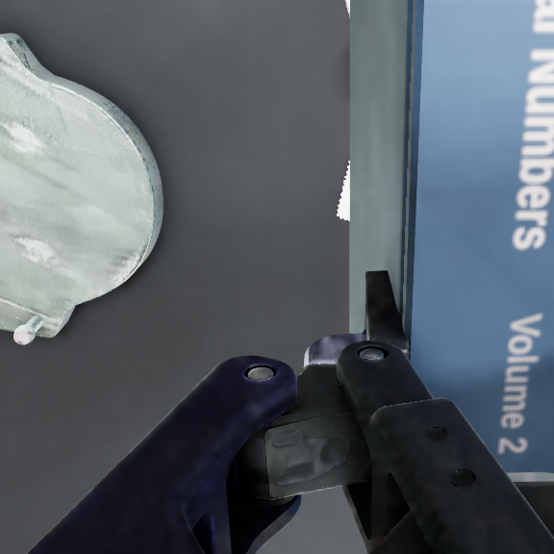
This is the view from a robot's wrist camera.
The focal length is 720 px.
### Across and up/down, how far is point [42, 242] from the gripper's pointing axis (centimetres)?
Left: 21.7 centimetres; down: 8.0 centimetres.

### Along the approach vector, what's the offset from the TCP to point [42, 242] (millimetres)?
About 272 millimetres.

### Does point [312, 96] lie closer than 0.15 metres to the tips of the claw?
No.

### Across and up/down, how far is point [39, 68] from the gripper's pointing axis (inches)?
Left: 8.2 inches; up: 0.9 inches.

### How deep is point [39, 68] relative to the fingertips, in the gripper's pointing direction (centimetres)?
About 28.5 centimetres.

